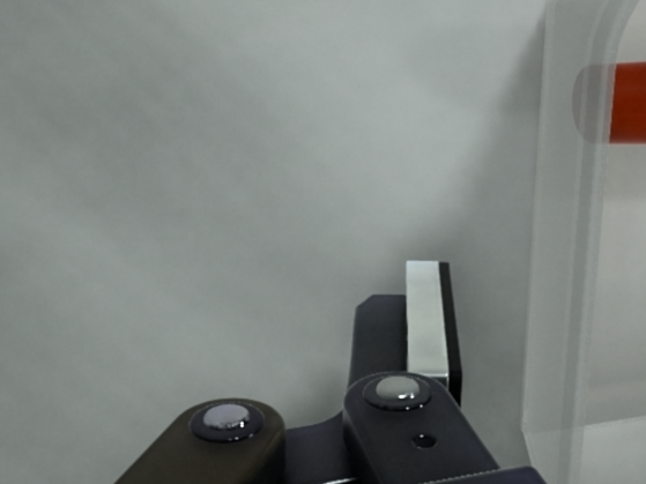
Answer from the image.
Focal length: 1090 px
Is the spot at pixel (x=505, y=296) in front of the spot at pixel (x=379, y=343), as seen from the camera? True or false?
false
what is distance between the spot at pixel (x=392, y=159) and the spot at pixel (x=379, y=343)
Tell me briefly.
54 mm or so.
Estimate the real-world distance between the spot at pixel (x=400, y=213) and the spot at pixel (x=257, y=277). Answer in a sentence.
I'd say 27 mm.
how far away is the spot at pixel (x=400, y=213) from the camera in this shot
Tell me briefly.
About 193 mm from the camera.
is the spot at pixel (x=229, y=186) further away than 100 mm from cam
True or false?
true
